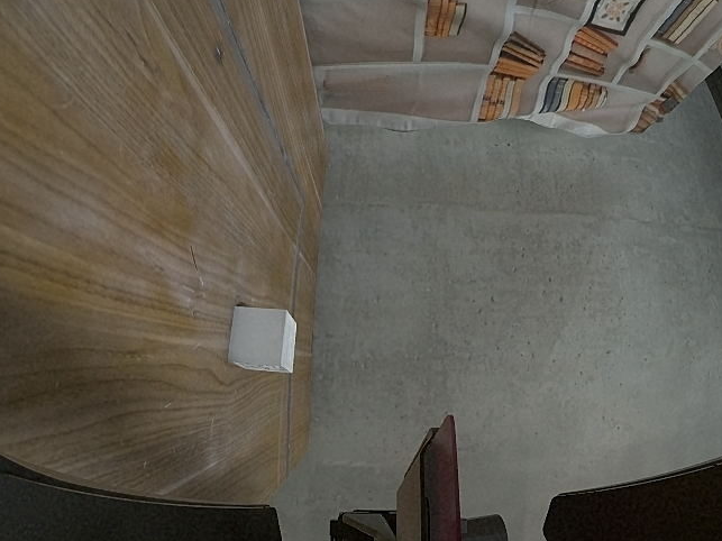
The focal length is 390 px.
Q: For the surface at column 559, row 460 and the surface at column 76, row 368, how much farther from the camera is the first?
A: 63.1 centimeters
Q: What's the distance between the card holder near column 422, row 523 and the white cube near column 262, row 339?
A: 29.8 centimeters
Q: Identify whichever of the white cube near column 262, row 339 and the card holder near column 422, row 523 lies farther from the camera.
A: the white cube
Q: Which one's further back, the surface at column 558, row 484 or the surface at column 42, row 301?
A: the surface at column 558, row 484
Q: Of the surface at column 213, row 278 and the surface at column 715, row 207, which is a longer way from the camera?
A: the surface at column 715, row 207
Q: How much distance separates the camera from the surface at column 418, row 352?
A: 84.6 centimeters
